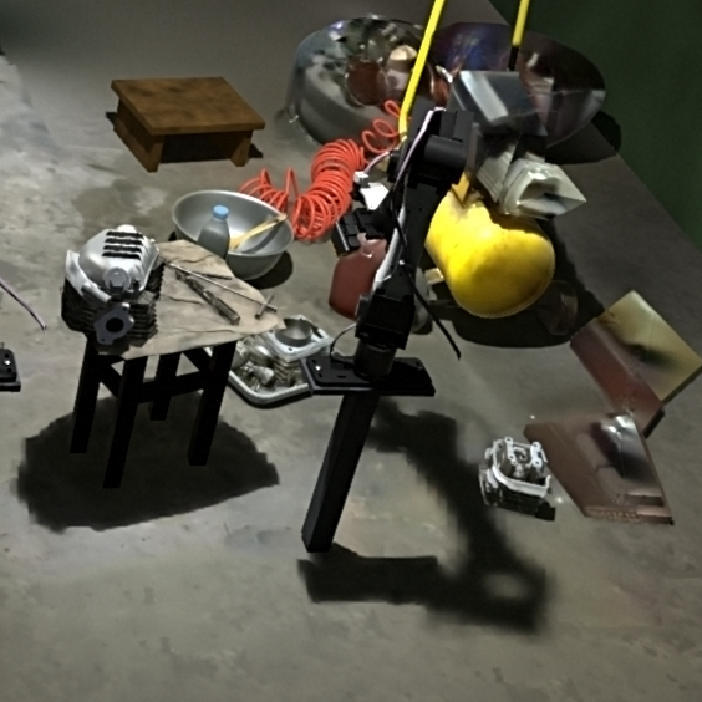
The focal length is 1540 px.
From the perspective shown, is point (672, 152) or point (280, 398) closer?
point (280, 398)

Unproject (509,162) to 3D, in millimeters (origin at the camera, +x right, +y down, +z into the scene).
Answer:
(324, -385, 3137)

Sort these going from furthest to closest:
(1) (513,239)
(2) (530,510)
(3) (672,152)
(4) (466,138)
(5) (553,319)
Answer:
(3) (672,152) > (5) (553,319) > (1) (513,239) > (2) (530,510) > (4) (466,138)

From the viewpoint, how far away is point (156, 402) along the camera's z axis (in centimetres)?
281.0

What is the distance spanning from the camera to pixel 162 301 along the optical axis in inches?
100.77

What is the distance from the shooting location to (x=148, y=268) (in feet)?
8.068

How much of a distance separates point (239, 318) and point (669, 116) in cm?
194.7

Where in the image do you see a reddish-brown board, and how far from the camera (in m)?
(622, 444), 3.069 m

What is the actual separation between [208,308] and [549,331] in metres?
1.099

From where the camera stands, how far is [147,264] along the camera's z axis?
8.040 feet

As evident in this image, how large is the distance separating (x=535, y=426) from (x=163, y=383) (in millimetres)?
853

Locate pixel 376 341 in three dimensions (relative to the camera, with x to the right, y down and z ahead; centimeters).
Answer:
(4.0, -1.5, 240.7)

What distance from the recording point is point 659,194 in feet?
13.577

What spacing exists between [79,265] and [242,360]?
0.630 metres

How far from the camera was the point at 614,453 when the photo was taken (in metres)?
3.036

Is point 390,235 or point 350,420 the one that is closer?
point 350,420

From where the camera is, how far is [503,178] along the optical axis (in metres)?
3.158

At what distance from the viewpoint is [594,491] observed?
2961mm
